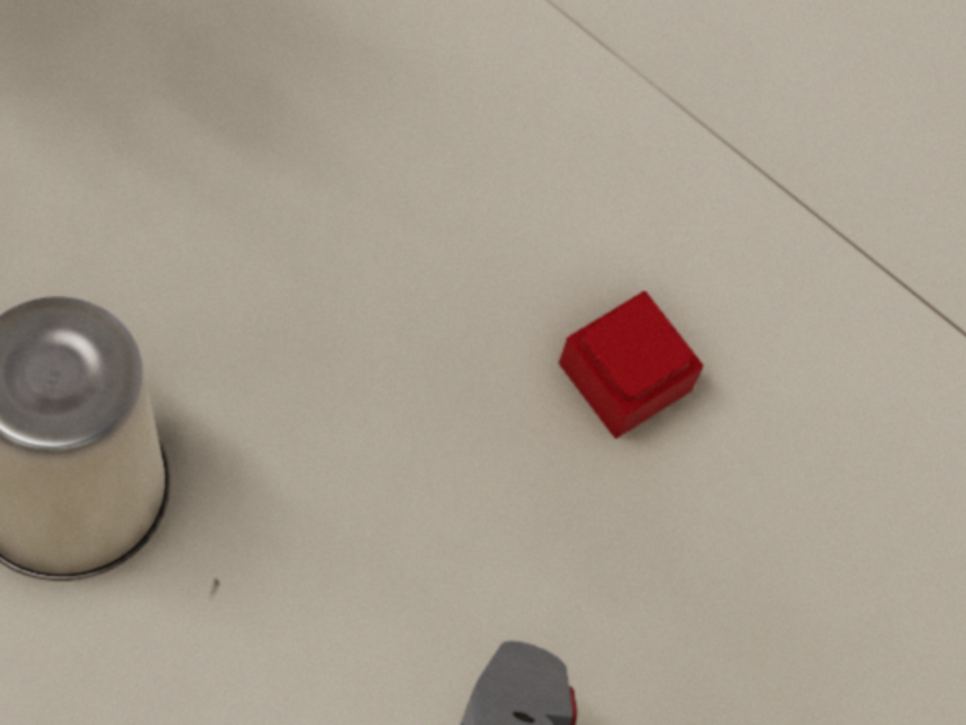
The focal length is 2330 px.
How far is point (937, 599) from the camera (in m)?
0.728
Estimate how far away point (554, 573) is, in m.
0.711
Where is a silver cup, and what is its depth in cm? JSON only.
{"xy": [92, 439], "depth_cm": 62.1}
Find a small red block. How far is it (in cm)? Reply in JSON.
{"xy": [626, 385], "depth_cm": 71.9}
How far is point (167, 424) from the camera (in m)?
0.714
